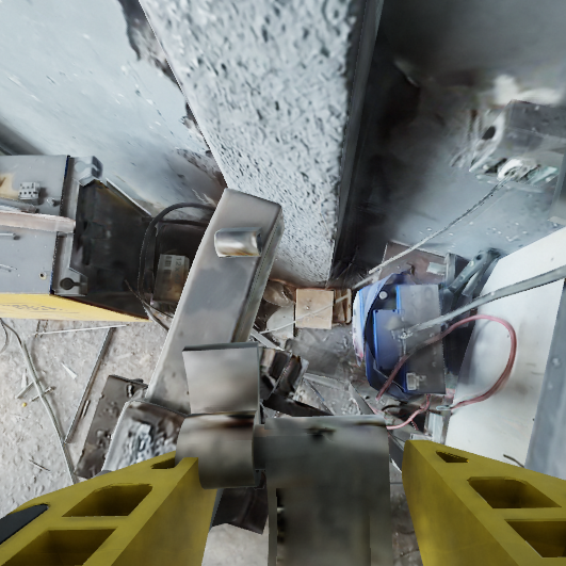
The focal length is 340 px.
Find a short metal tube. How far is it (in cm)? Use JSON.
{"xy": [252, 237], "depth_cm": 25.0}
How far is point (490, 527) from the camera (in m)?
0.05
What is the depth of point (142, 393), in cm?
32.7
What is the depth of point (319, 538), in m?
0.08
